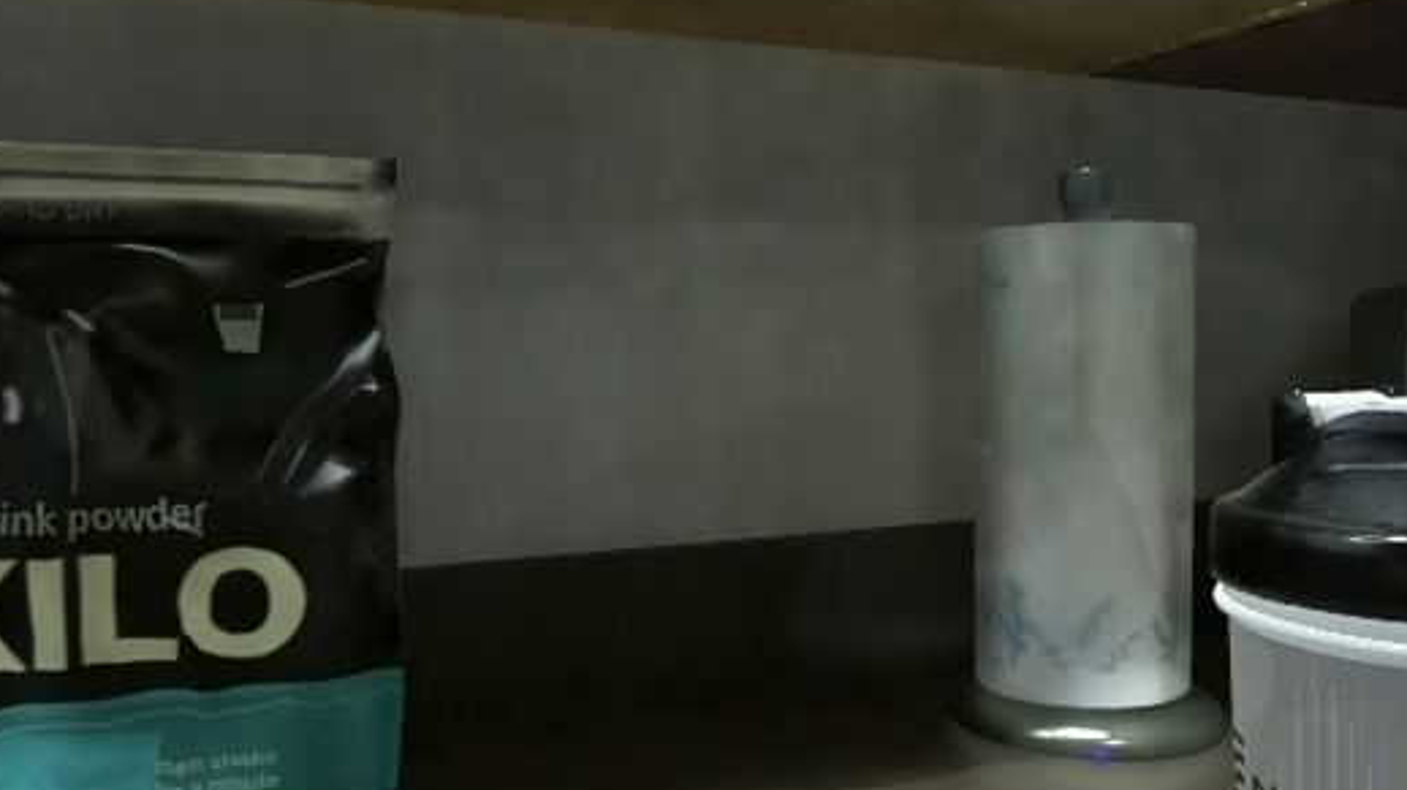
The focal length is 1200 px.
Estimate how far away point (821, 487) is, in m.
0.830
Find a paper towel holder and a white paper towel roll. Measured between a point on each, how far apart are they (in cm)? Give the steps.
Paper towel holder: pixel (1112, 731), depth: about 67.6 cm
White paper towel roll: pixel (1104, 606), depth: about 68.9 cm
Difference in the image plane: about 6.8 cm
Depth difference = 68.9 - 67.6 = 1.3 cm
Total distance = sqrt(difference in the image plane^2 + depth difference^2) = sqrt(6.8^2 + 1.3^2) = 6.9 cm
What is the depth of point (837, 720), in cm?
74.9
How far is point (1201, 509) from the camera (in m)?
0.947
